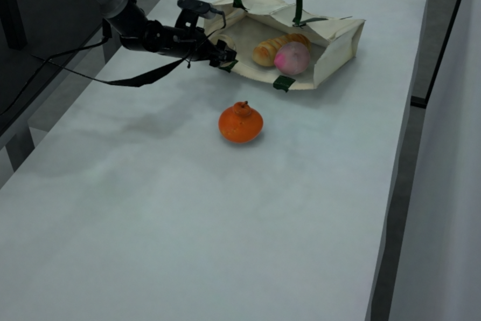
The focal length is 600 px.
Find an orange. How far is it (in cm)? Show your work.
Location: (238, 126)
Edges: (225, 138), (254, 109)
Span in pixels = √((254 - 225)² + (138 - 109)²) = 41 px
Physical span ≈ 8.2 cm
Distance = focal length × physical span / span in pixels = 600 × 8.2 / 41 = 120.0 cm
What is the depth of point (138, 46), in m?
1.071
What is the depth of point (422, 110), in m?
2.413
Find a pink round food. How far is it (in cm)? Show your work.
Location: (294, 58)
Edges: (278, 68), (307, 48)
Span in pixels = √((307 - 278)² + (68 - 48)²) = 35 px
Physical span ≈ 7.5 cm
Distance = focal length × physical span / span in pixels = 600 × 7.5 / 35 = 128.6 cm
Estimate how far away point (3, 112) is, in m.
1.075
